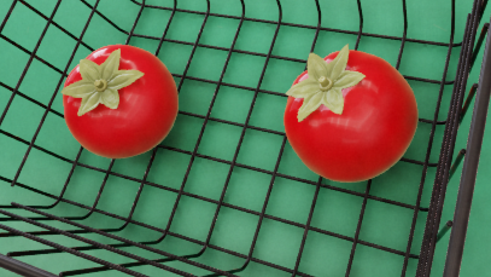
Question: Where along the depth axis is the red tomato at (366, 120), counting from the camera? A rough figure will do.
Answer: 27 centimetres

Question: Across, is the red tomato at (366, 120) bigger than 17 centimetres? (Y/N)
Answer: N

